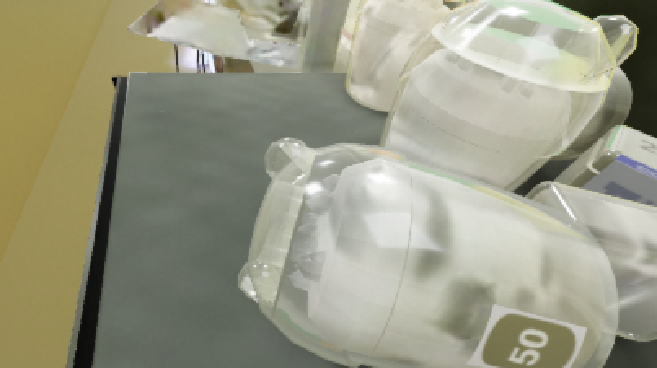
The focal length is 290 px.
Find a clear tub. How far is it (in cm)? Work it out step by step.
Position in the image: (450, 267)
Endpoints: (293, 236), (617, 328)
Size in the image = sqrt((617 - 293)**2 + (328 - 236)**2) = 337 px
True size ~ 8.2 cm
Depth = focal length * true size / size in the image = 290 * 8.2 / 337 = 7.1 cm
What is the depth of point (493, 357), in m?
0.070
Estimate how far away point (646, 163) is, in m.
0.136
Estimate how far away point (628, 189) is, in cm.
14.1
